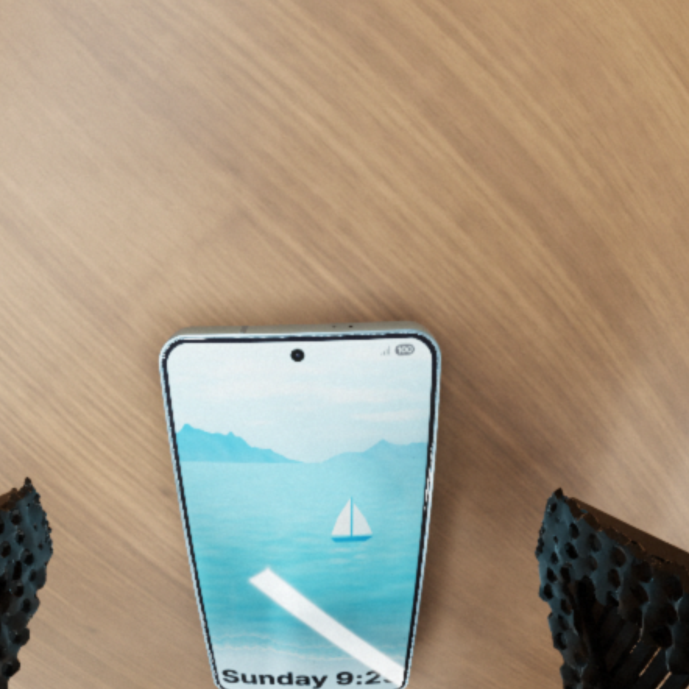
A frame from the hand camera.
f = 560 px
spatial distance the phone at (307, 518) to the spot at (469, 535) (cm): 5
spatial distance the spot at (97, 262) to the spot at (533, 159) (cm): 12
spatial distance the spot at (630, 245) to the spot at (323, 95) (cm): 9
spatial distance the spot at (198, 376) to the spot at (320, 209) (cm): 5
